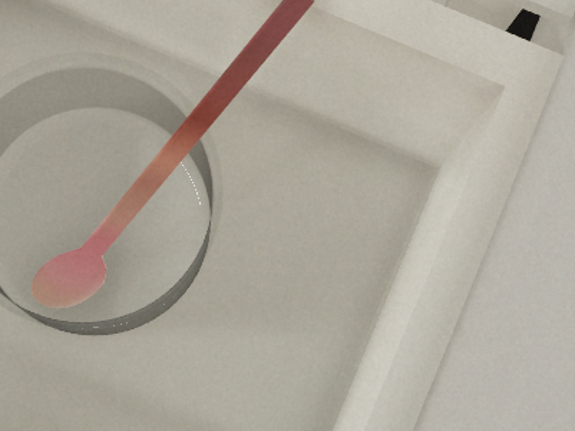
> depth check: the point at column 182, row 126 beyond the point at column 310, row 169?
no
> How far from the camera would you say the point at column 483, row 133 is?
It's about 43.0 cm away.
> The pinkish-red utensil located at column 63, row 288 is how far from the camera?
The depth is 50.8 cm.
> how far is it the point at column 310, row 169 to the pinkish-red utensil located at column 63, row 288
My estimate is 7.7 cm.
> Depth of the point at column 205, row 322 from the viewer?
52.6 cm or so.
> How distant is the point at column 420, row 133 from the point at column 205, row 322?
approx 7.9 cm
